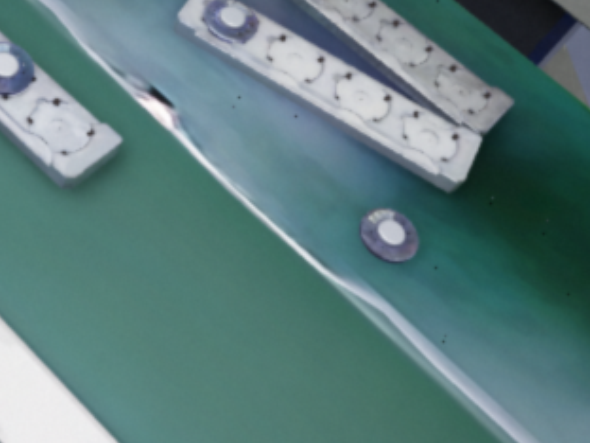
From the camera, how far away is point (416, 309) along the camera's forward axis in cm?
62.1

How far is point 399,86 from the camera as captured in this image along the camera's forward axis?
712 mm

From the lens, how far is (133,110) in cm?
62.0

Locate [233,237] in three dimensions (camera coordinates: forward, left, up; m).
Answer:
(0.600, 0.038, -0.009)

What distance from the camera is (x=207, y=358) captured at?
55.3 cm

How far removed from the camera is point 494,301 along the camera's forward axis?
646 millimetres

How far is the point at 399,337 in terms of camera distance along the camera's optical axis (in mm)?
608

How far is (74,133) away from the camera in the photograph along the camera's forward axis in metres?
0.581

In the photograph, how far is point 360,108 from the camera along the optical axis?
2.211 ft

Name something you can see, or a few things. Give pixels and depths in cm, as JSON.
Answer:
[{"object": "light-grey tray", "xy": [52, 131], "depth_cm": 57.6}, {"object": "empty tray", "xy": [396, 59], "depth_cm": 71.2}]

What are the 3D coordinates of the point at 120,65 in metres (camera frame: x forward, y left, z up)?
(0.633, 0.112, 0.100)
